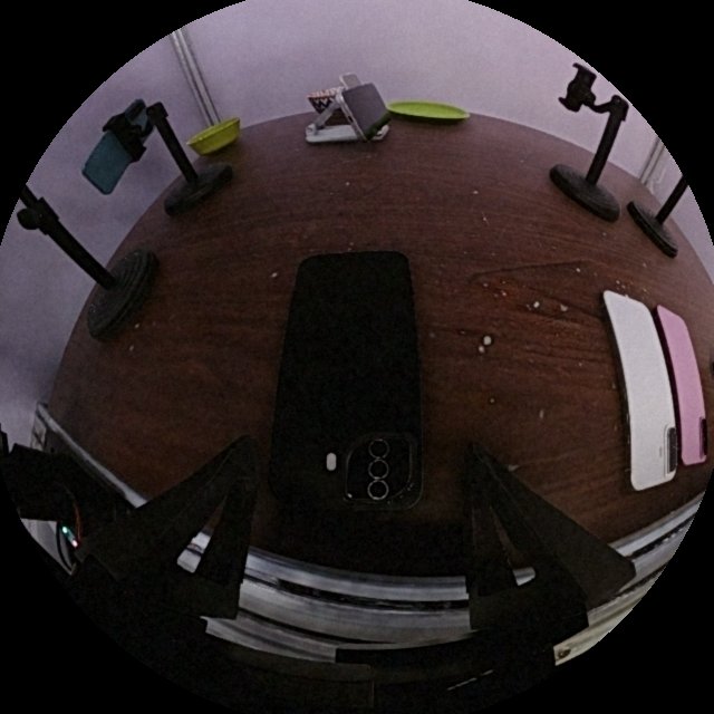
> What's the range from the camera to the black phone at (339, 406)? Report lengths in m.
0.12 m.
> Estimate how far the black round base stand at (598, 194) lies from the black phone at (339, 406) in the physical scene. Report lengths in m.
0.37 m.
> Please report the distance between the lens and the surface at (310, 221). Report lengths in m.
0.19 m.
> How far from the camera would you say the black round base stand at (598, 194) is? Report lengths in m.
0.17 m.
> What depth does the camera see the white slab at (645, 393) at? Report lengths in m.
0.09 m.
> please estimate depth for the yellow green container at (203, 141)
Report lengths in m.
0.28 m.
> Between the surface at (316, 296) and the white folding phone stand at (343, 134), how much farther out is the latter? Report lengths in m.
0.11 m.
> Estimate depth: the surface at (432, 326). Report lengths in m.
0.14 m.
